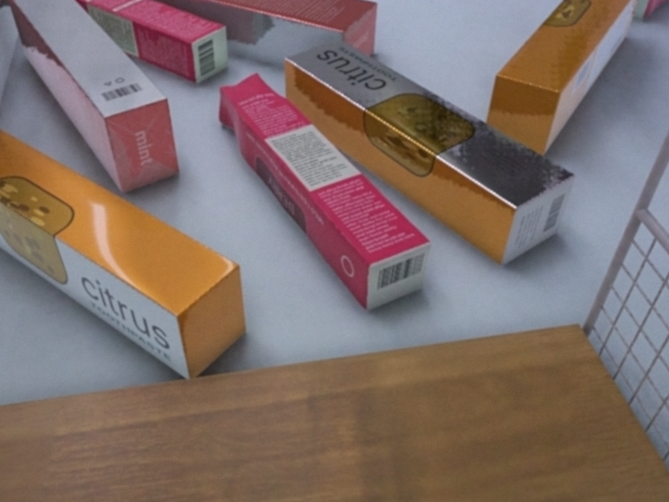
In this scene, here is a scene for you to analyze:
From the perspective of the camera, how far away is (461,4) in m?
0.587

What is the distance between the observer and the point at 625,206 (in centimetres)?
39.3

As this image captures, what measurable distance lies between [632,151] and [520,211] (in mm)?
145

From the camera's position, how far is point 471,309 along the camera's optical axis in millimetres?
332

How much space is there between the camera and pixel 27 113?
454 mm

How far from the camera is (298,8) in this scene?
1.603 feet

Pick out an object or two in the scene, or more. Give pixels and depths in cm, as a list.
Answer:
- orange toothpaste box (97,230): 30.1 cm

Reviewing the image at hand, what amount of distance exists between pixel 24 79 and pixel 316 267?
0.950ft

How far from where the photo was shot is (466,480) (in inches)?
9.83

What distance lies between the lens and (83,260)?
293 millimetres

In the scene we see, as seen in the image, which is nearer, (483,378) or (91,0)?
(483,378)

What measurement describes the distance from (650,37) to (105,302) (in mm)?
462

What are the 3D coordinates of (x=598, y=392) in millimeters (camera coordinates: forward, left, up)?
(281, -106, -57)

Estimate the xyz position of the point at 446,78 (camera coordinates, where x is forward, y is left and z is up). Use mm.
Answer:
(496, -79, 123)

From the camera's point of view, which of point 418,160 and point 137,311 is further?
point 418,160

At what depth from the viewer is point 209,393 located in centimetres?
27.4

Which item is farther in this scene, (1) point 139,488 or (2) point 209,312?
(2) point 209,312

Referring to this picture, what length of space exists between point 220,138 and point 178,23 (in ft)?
0.357
